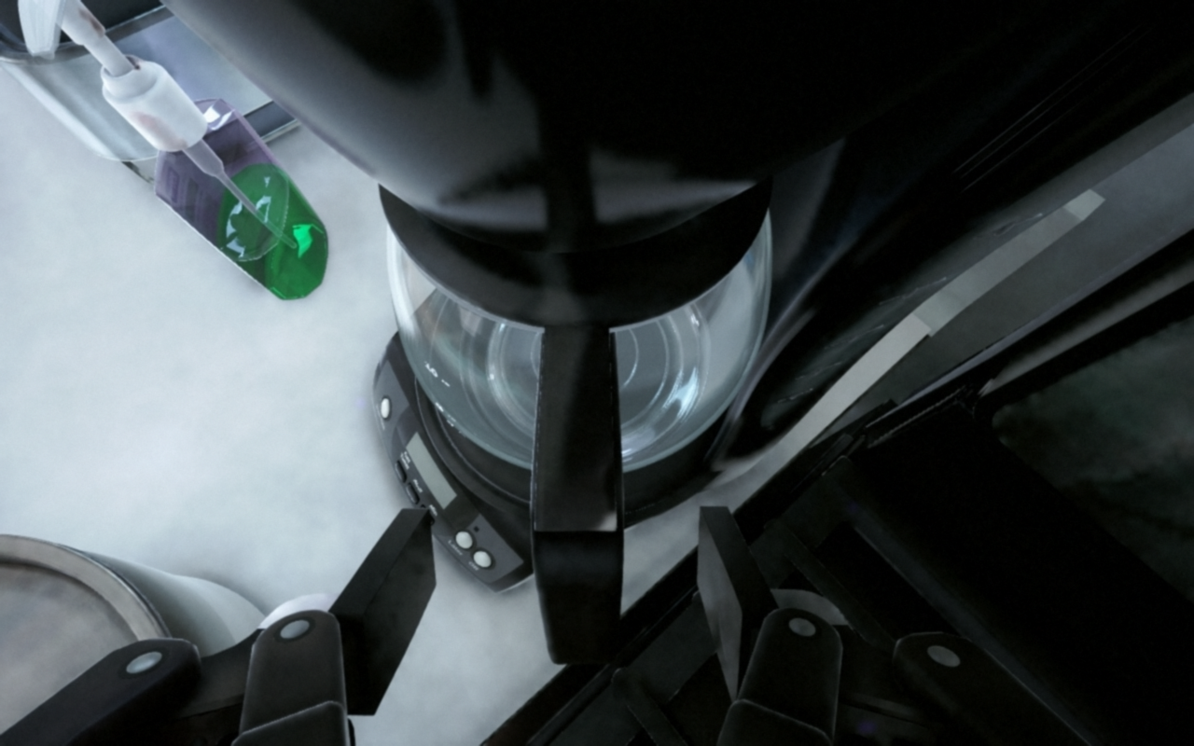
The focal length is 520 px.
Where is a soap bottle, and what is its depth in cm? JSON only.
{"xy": [237, 185], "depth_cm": 26.5}
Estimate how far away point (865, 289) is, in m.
0.088
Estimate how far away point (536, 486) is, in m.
0.104
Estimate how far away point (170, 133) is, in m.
0.241
